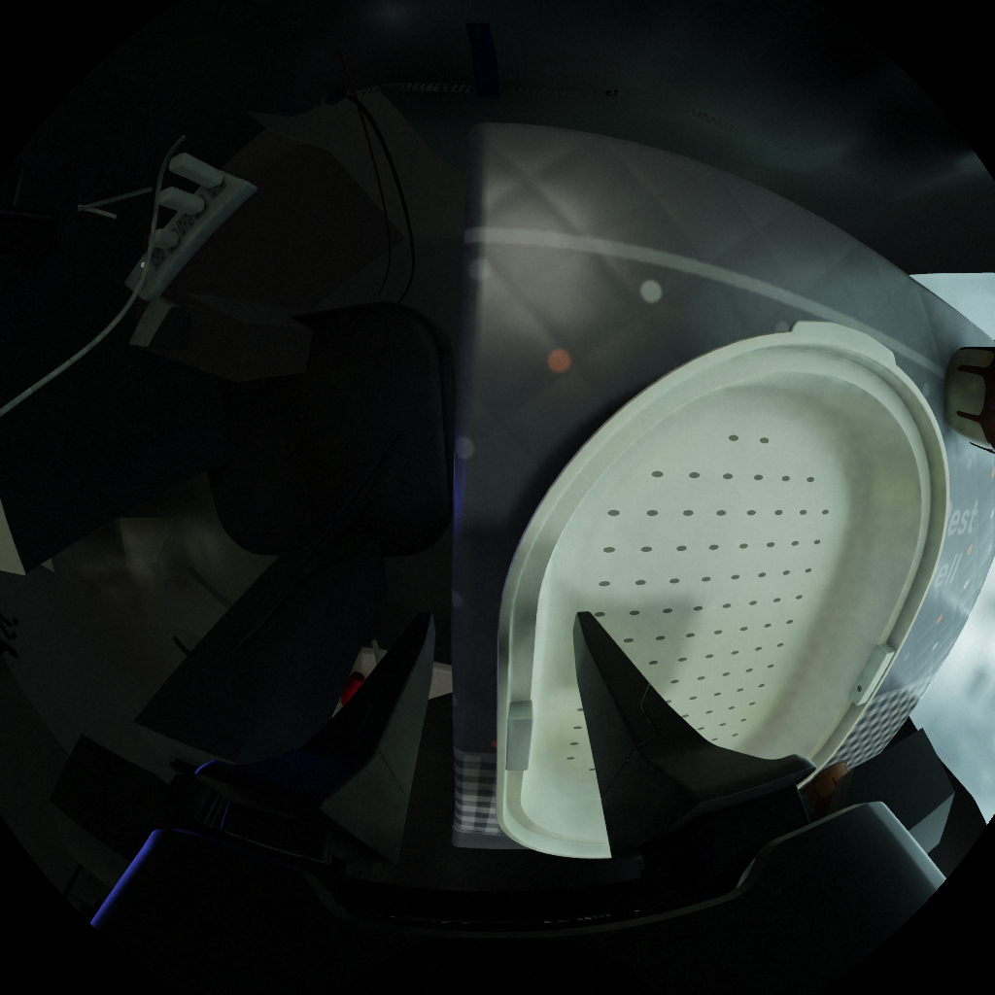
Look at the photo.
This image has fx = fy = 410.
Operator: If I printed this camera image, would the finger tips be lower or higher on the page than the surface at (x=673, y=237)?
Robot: lower
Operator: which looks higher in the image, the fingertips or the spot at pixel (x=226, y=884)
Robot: the fingertips
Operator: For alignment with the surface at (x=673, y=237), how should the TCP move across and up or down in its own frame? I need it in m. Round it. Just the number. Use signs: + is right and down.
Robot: [0.07, -0.12]
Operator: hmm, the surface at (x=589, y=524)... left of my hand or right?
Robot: right
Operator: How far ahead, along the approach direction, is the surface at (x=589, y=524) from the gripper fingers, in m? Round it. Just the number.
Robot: 0.05
